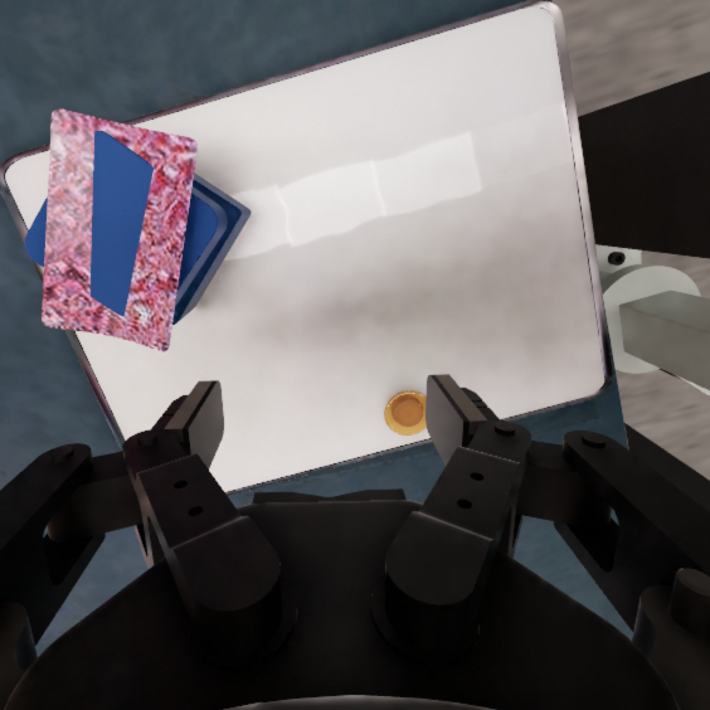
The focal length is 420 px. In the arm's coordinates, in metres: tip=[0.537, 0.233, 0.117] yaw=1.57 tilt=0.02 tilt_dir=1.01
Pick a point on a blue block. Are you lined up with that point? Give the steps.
Blue block: at (123, 184)
Where the gripper would land: (318, 327)
Gap right in the picture ≈ -0.078 m
Gap up in the picture ≈ 0.080 m
Picture right, in the arm's axes = (cos(yaw), sin(yaw)) = (cos(1.57), sin(1.57)) = (0.001, 1.000)
Picture up, in the arm's axes = (-sin(yaw), cos(yaw)) = (-1.000, 0.001)
Move = gap right × picture right + gap up × picture up = -0.078 × (0.001, 1.000) + 0.080 × (-1.000, 0.001) = (-0.080, -0.078) m
Goal = tip + move = (0.537, 0.233) + (-0.080, -0.078) = (0.457, 0.155) m
Length of the move = √((-0.080)² + (-0.078)²) = 0.112 m
Lined up (within 0.02 m)? 0.112 ≥ 0.02, so no
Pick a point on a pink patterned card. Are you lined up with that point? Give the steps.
Pink patterned card: at (69, 307)
Where the gripper would land: (318, 327)
Gap right in the picture ≈ -0.107 m
Gap up in the picture ≈ 0.030 m
Picture right, in the arm's axes = (cos(yaw), sin(yaw)) = (cos(1.57), sin(1.57)) = (0.001, 1.000)
Picture up, in the arm's axes = (-sin(yaw), cos(yaw)) = (-1.000, 0.001)
Move = gap right × picture right + gap up × picture up = -0.107 × (0.001, 1.000) + 0.030 × (-1.000, 0.001) = (-0.030, -0.107) m
Goal = tip + move = (0.537, 0.233) + (-0.030, -0.107) = (0.507, 0.126) m
Length of the move = √((-0.030)² + (-0.107)²) = 0.111 m
Lined up (within 0.02 m)? 0.111 ≥ 0.02, so no
